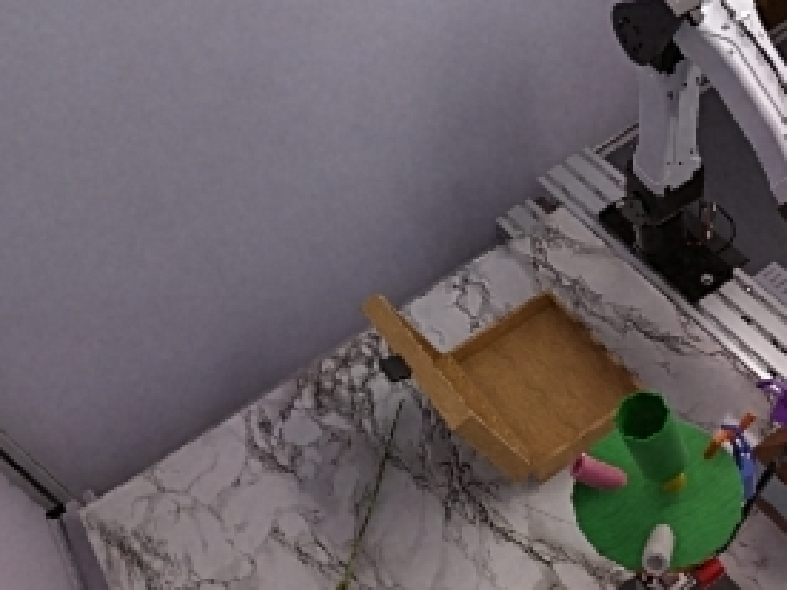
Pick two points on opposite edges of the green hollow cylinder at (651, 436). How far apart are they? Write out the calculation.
Physical size ≈ 3.6 cm
Endpoints: (627, 449), (677, 424)
Size in the image = sqrt((677 - 627)^2 + (449 - 424)^2) = 56 px
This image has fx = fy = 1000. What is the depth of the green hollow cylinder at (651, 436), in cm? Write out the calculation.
Distance from the camera = focal length * physical size / size in the image = 1000 * 3.6 / 56 = 64.3 cm
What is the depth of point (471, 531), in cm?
105.9
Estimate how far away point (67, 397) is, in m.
1.162
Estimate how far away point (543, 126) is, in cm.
134.5
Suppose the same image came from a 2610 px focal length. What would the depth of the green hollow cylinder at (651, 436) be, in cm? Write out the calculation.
Distance from the camera = focal length * physical size / size in the image = 2610 * 3.6 / 56 = 167.8 cm
